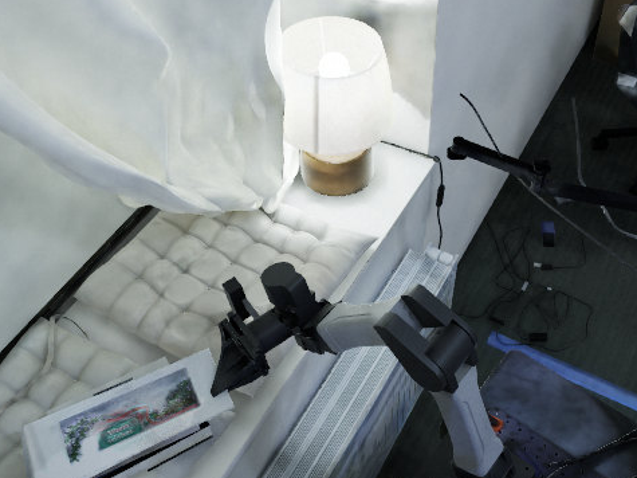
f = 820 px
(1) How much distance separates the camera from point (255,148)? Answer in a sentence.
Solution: Its depth is about 1.60 m.
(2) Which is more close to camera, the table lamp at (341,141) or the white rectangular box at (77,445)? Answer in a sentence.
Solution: The white rectangular box is closer to the camera.
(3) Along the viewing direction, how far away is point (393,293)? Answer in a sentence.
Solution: I'd estimate 1.89 m.
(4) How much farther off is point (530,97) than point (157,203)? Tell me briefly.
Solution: About 1.33 m.
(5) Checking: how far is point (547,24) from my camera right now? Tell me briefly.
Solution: Roughly 2.51 m.
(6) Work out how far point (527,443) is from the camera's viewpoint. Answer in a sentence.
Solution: Point (527,443) sits about 1.41 m away.
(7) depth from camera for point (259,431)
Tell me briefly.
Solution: Depth: 1.54 m.
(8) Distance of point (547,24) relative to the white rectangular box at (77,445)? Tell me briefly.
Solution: Roughly 1.92 m.
